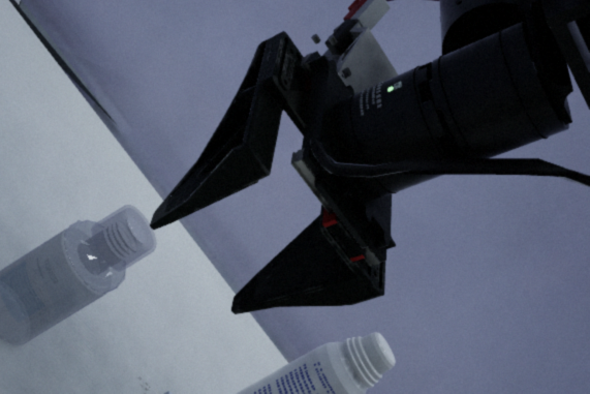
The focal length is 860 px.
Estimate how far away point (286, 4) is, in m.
0.847
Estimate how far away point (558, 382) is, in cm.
99.9
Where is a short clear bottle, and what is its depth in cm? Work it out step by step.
Location: (67, 279)
Opposite edges: (28, 252), (68, 316)
Size in pixels = √((68 − 28)² + (316 − 252)²) = 75 px
Real size ≈ 4.4 cm
Distance from the camera = focal length × real size ÷ size in pixels = 860 × 4.4 ÷ 75 = 50.5 cm
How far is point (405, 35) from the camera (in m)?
0.858
